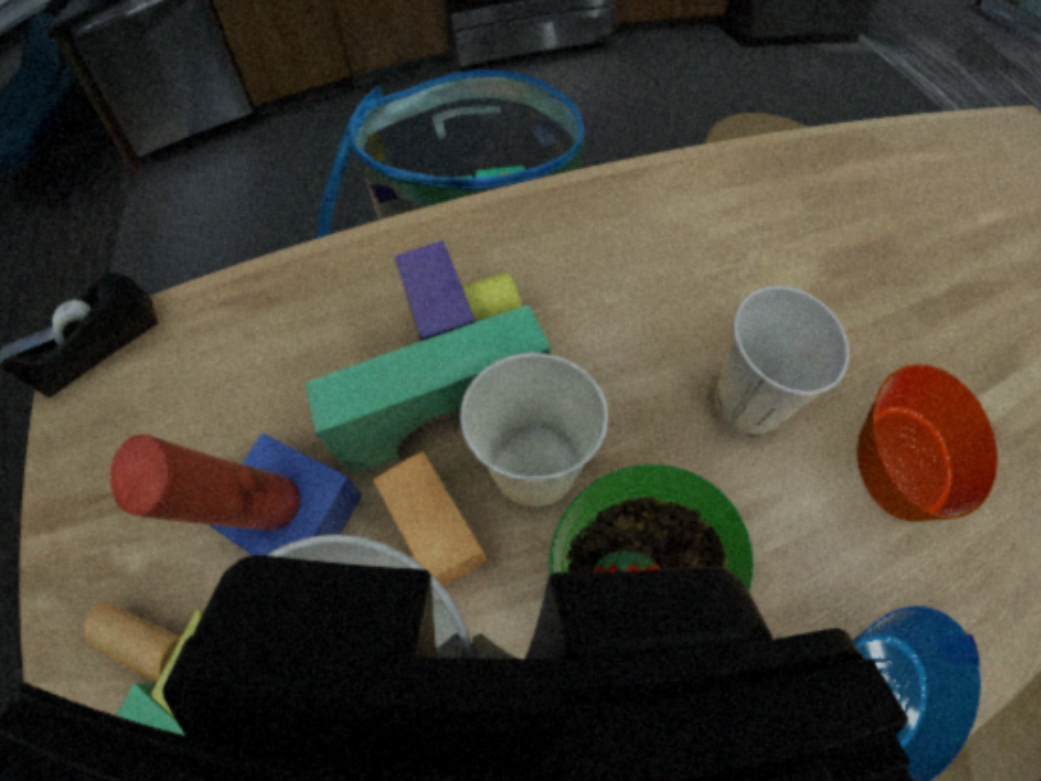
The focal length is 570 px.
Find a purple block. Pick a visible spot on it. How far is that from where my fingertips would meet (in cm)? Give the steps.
Where the fingertips would meet: at (467, 645), depth ≈ 14.6 cm
Purple block: at (437, 271), depth ≈ 38.3 cm
Ahead = object depth - fingertip depth = 38.3 - 14.6 = 23.7 cm
Right of the fingertips ≈ -2.7 cm
Down from the fingertips ≈ -13.5 cm
Straight-line distance = √(ahead² + right² + down²) = √(23.7² + (-2.7)² + (-13.5)²) = 27.4 cm
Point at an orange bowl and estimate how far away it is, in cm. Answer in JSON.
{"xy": [923, 478], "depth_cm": 33.8}
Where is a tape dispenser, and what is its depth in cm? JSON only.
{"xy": [76, 326], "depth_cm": 42.9}
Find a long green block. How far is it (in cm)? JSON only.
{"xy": [381, 399], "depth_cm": 33.5}
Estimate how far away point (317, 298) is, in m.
0.479
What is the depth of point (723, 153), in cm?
54.0
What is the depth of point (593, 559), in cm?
33.5
